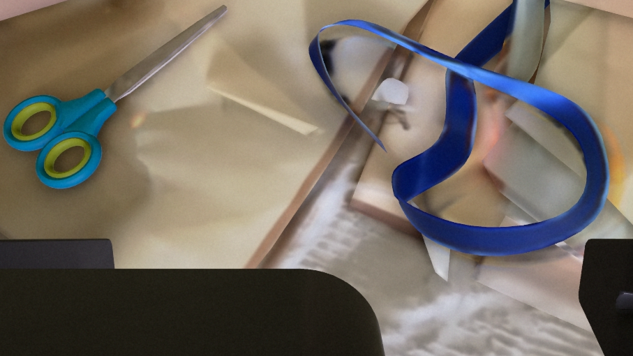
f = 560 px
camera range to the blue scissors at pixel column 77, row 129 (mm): 330
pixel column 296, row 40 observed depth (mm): 359
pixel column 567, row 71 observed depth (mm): 336
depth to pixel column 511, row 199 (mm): 314
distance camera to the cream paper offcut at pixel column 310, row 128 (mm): 330
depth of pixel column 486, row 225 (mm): 314
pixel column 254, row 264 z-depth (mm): 302
